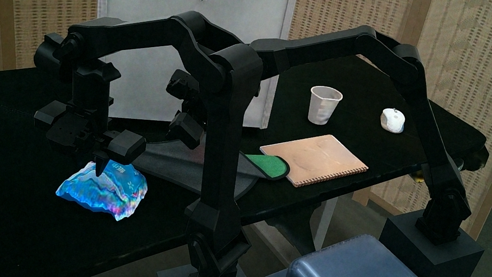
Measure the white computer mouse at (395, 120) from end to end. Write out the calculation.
True span ≈ 6.1 cm
Edge pixels: (380, 120), (404, 120)
Span in pixels = 404 - 380 = 24 px
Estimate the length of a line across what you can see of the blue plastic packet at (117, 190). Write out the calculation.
True span ≈ 13.0 cm
Edge pixels: (77, 172), (140, 200)
Span in pixels = √((140 - 77)² + (200 - 172)²) = 69 px
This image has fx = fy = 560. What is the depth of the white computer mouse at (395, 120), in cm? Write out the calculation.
Distance from the camera = focal length · true span / span in pixels = 560 · 6.1 / 24 = 142.3 cm
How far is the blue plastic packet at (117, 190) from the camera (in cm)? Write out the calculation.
Distance from the camera = focal length · true span / span in pixels = 560 · 13.0 / 69 = 105.5 cm
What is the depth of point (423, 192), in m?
2.214
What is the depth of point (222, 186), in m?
0.785
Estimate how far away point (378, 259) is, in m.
0.996
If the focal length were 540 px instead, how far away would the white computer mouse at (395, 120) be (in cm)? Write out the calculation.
Distance from the camera = focal length · true span / span in pixels = 540 · 6.1 / 24 = 137.2 cm
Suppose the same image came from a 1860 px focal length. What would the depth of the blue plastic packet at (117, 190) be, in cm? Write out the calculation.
Distance from the camera = focal length · true span / span in pixels = 1860 · 13.0 / 69 = 350.4 cm
